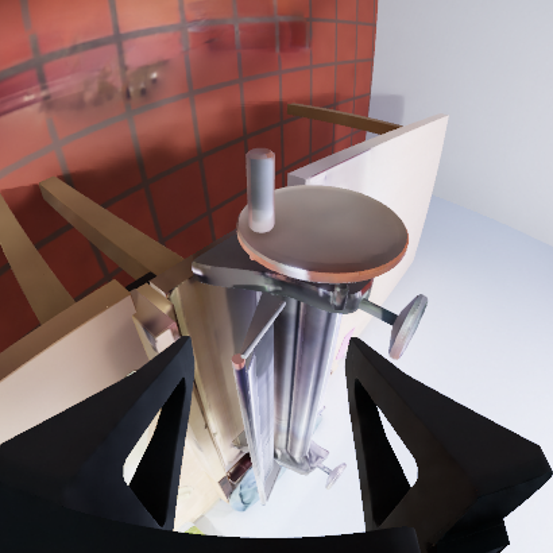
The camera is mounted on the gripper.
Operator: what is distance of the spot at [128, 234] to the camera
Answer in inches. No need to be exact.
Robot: 20
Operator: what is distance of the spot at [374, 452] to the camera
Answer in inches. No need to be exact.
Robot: 4
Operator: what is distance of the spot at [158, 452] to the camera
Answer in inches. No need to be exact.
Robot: 3
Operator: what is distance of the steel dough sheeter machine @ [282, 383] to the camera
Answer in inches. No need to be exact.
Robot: 18
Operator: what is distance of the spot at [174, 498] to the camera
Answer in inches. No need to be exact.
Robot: 3
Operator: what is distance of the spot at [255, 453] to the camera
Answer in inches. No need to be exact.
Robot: 15
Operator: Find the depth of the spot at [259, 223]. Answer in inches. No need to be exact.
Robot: 11
